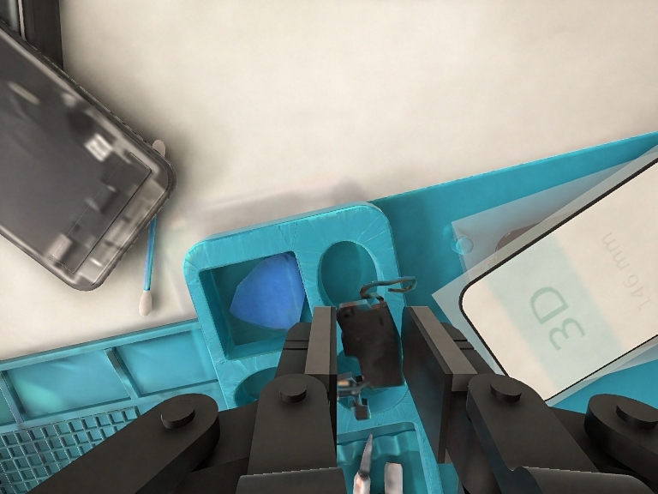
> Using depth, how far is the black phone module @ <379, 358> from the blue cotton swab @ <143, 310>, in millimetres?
111 millimetres.
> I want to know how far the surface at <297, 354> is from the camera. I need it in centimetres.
8.0 centimetres.
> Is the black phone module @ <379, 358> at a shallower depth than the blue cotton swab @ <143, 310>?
Yes.
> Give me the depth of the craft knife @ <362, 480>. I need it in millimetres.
161 millimetres.
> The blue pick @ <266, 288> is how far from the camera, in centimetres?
14.7 centimetres.
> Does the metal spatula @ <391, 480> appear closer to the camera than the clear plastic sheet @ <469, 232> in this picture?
No.
